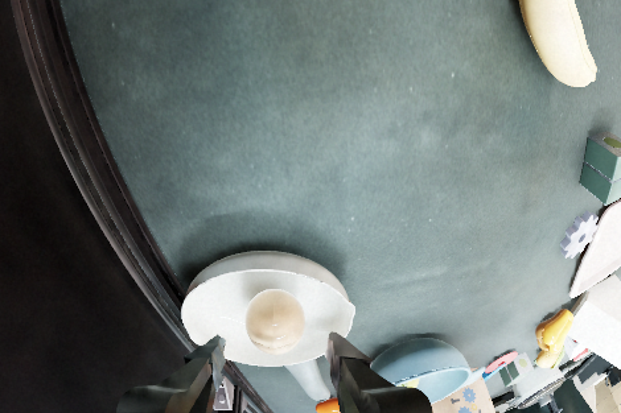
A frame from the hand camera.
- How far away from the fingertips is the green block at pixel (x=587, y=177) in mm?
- Roughly 272 mm
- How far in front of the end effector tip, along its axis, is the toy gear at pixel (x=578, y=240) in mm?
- Roughly 43 mm
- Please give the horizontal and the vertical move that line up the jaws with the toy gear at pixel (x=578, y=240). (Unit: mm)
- Right by 294 mm, then up by 36 mm
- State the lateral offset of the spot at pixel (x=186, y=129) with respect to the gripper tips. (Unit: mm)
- Left by 47 mm
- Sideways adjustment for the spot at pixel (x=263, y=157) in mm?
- Left by 6 mm
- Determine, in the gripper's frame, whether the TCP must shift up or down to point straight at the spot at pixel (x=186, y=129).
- Up
